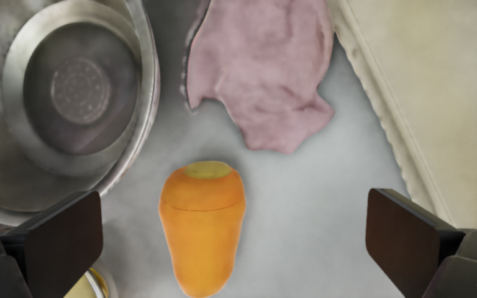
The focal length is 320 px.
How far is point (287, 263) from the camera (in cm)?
30.9
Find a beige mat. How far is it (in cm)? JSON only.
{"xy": [404, 161], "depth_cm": 27.5}
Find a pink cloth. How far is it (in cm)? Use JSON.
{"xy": [288, 41], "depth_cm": 26.6}
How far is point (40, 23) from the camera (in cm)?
32.2
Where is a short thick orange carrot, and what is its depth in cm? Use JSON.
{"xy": [213, 254], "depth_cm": 26.2}
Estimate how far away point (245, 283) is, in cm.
32.0
